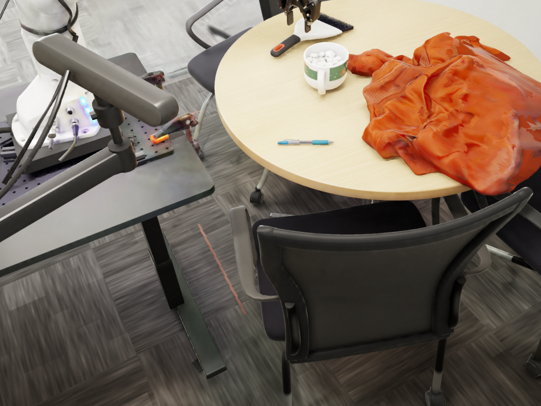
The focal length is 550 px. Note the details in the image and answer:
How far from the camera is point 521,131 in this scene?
1216 mm

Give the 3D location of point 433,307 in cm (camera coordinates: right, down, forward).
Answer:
(36.7, 23.7, 123.3)

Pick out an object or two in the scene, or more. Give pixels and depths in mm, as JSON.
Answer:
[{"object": "orange-red cloth", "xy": [451, 82], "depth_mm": 1267}, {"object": "blue pen", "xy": [288, 143], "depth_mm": 1329}, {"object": "chair", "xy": [324, 261], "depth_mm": 991}]

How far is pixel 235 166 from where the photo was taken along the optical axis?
2.309 m

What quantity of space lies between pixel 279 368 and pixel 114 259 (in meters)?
0.746

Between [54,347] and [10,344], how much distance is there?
0.489ft

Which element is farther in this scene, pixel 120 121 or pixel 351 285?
pixel 351 285

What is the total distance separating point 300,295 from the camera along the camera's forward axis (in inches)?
44.69

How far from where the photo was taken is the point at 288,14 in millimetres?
1549

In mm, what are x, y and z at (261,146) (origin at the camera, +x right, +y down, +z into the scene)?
(-23, -138, 1337)

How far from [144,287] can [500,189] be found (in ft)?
4.036

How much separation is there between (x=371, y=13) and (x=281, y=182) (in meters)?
0.762

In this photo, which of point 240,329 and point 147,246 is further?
point 147,246

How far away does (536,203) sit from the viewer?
152.6cm

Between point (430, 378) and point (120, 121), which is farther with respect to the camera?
point (430, 378)

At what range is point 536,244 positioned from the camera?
1422 mm

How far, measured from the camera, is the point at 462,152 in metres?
1.201

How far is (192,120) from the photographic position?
125.3 cm
